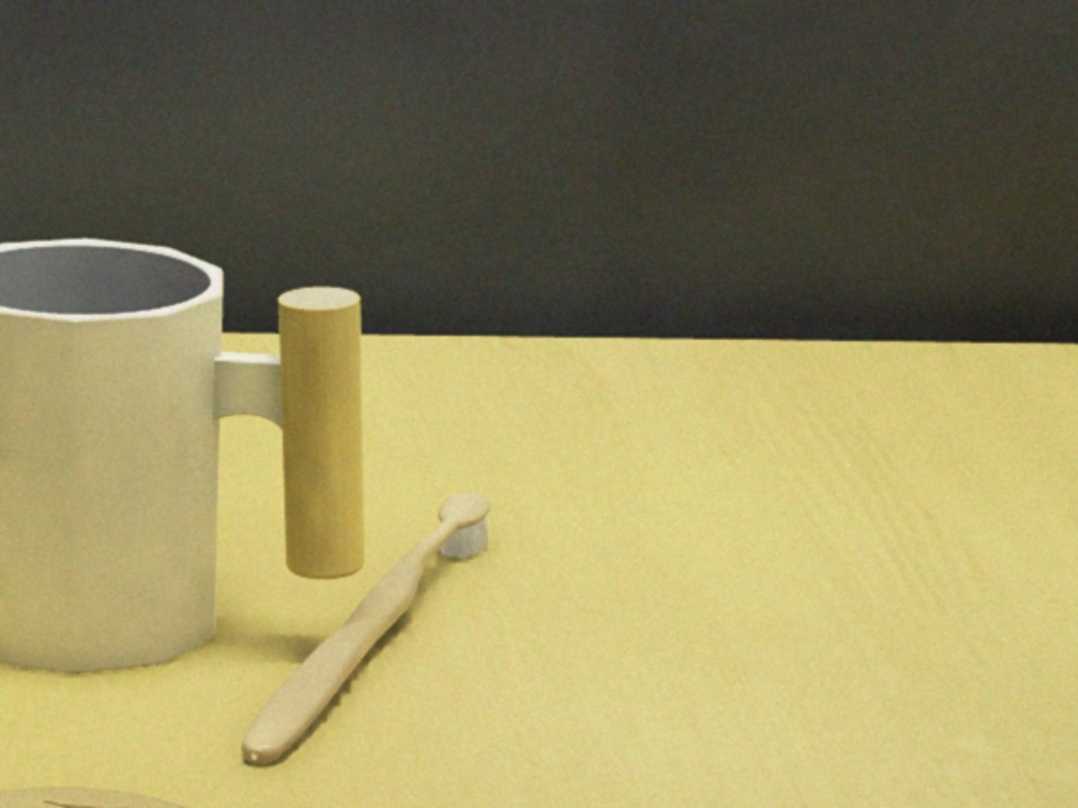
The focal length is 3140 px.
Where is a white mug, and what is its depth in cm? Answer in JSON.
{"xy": [49, 440], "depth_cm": 87.1}
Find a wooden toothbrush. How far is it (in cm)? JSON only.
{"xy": [465, 535], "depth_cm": 99.0}
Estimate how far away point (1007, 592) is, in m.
0.986
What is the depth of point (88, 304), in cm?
93.8
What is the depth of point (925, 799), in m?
0.839
